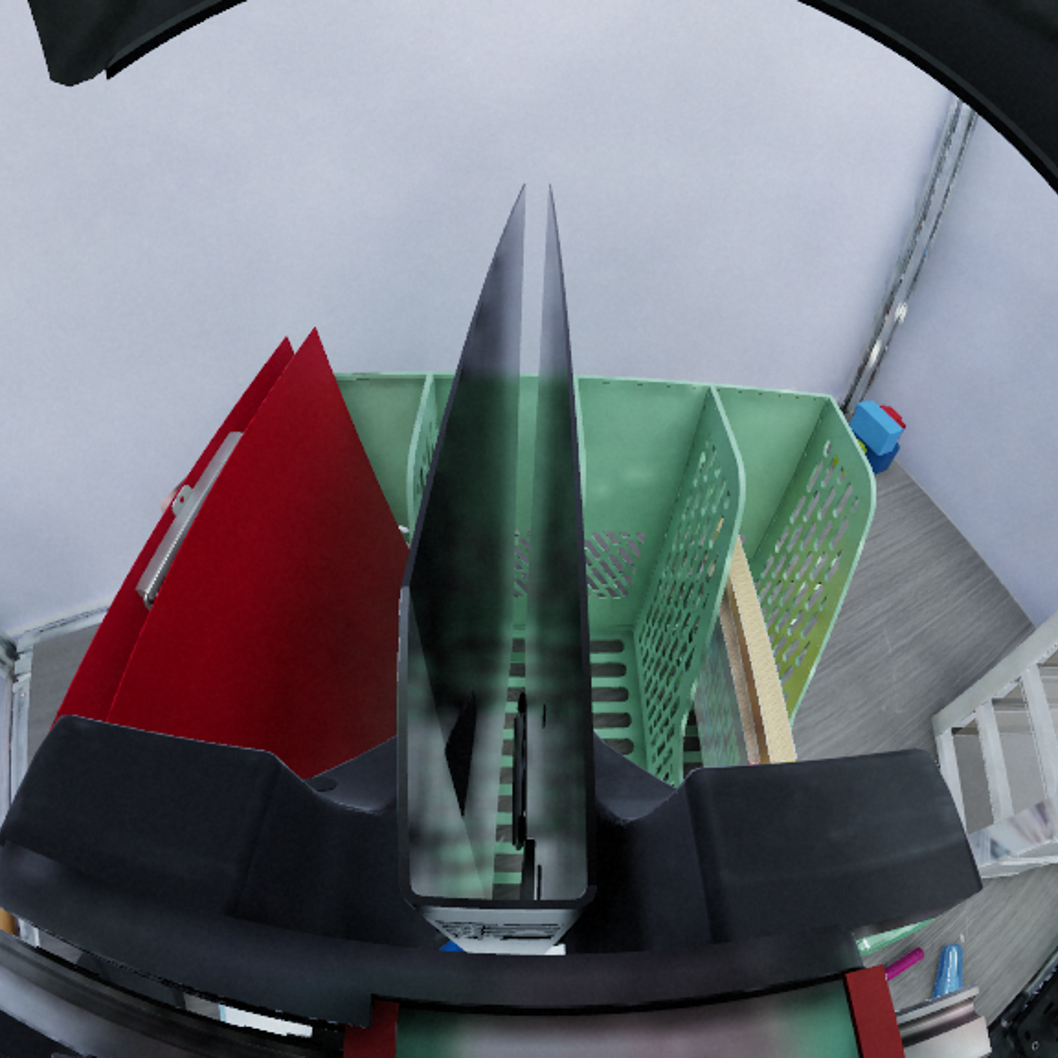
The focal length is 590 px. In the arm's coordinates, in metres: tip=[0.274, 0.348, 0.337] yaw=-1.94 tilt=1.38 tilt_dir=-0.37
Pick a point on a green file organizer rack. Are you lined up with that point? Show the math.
Green file organizer rack: pixel (640, 432)
Spot straight below the gripper: (508, 864)
Offset right in the picture ≈ 0.072 m
Offset up in the picture ≈ 0.211 m
Picture right, in the arm's axes = (cos(yaw), sin(yaw)) = (cos(-1.94), sin(-1.94)) = (-0.361, -0.933)
Picture up, in the arm's axes = (-sin(yaw), cos(yaw)) = (0.933, -0.361)
Move = offset right × picture right + offset up × picture up = 0.072 × (-0.361, -0.933) + 0.211 × (0.933, -0.361) = (0.171, -0.143) m
Target = tip + move = (0.274, 0.348) + (0.171, -0.143) = (0.445, 0.205) m
Length of the move = √(0.171² + (-0.143)²) = 0.223 m
Lined up (within 0.02 m)? 0.223 ≥ 0.02, so no
